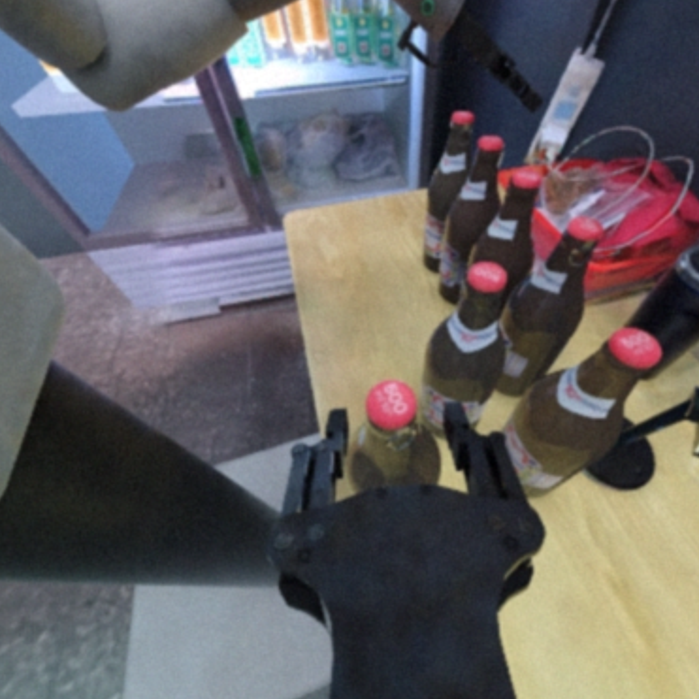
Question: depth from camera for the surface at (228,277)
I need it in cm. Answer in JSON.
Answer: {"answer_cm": 139.8}

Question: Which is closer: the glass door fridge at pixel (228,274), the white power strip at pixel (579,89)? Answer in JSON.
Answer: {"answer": "white power strip"}

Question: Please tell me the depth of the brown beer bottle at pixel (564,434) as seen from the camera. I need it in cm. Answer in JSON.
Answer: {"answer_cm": 22.6}

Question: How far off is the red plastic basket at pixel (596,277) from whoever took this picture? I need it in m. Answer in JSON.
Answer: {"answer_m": 0.435}

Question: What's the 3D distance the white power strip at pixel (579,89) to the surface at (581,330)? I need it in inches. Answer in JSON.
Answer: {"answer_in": 16.0}

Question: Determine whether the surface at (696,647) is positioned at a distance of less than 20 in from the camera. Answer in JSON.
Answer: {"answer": true}

